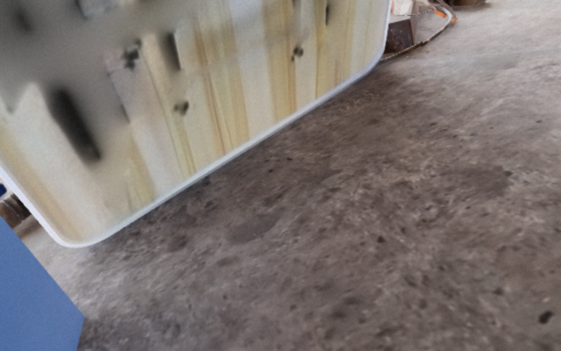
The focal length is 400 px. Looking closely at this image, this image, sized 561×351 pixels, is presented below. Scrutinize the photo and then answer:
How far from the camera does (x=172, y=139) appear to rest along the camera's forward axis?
20.09 inches

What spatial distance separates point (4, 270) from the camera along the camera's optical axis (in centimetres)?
32.3

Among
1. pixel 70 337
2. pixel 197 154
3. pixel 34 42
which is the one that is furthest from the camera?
pixel 197 154

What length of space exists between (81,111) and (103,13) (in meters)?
0.101

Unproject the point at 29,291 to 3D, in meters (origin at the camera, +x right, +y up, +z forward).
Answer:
(-0.212, -0.098, 0.342)

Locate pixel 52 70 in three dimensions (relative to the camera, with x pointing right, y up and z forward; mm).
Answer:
(-209, 96, 371)

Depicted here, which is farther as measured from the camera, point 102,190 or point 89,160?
point 102,190

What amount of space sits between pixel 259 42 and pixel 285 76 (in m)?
0.082

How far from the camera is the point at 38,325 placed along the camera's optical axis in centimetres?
33.6

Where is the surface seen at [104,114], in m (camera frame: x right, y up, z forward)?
(-0.187, 0.065, 0.430)

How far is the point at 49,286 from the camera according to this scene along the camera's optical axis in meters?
0.373

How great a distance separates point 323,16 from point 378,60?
197mm

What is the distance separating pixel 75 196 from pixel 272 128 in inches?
11.67

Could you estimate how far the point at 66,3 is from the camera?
349 millimetres

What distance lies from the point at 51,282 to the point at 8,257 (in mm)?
56

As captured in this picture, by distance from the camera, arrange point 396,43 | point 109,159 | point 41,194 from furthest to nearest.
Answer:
1. point 396,43
2. point 109,159
3. point 41,194

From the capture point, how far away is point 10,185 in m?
0.399

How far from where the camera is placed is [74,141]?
16.69 inches

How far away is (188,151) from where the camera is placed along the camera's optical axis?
0.540 meters

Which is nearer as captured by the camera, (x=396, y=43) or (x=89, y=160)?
(x=89, y=160)

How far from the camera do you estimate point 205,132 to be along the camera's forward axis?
542mm

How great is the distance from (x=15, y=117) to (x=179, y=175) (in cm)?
21.8

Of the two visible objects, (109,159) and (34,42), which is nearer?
(34,42)
